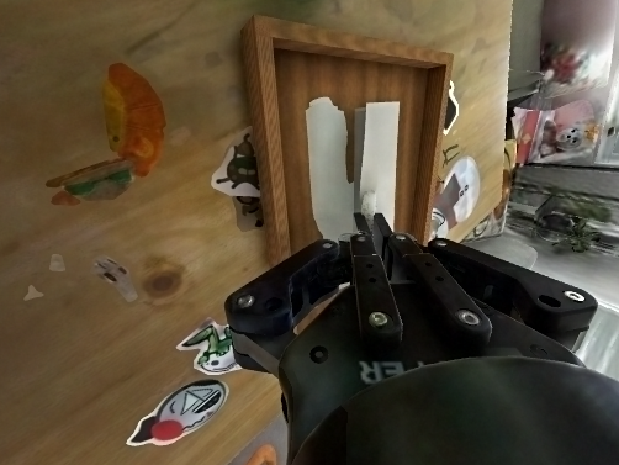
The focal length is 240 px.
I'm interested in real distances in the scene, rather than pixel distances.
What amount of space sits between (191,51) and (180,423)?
0.251 meters

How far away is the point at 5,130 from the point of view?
105 millimetres

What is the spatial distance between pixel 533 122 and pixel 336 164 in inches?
57.89

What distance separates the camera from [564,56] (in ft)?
2.510

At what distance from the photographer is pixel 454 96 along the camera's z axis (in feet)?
0.728

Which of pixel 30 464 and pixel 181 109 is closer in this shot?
pixel 181 109

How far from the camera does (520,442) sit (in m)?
0.027

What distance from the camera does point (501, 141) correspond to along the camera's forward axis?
29.4 centimetres

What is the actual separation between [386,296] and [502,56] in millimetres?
330

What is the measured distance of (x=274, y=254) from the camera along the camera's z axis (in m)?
0.171

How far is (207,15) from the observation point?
0.117 meters

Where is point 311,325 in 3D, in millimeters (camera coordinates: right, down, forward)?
(2, 28, 79)

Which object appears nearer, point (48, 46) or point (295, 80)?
point (48, 46)

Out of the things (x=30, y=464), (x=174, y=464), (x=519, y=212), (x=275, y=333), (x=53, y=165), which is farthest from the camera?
(x=519, y=212)

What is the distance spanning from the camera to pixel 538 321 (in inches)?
3.02

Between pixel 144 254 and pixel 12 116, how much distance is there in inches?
3.08

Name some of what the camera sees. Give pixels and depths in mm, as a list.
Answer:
- wooden tray wall (265,101): 122 mm

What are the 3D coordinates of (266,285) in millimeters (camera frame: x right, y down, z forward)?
(-15, 19, 94)
